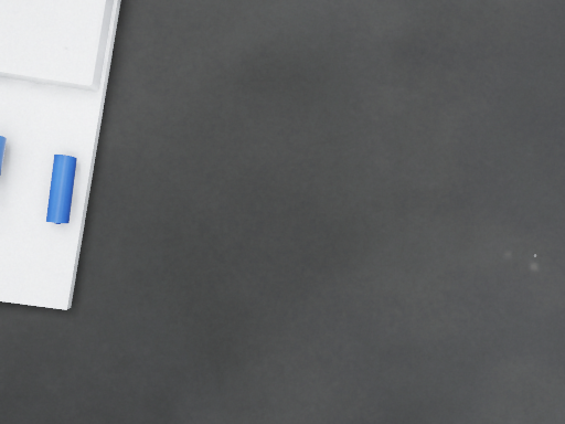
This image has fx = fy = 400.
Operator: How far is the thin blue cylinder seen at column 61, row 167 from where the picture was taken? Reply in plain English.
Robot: Its depth is about 285 mm.
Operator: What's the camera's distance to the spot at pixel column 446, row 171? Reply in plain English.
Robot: 322 mm or so.
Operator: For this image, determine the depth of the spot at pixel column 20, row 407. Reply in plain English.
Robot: It's about 299 mm away.
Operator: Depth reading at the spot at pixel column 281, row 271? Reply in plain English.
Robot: It's 312 mm away.
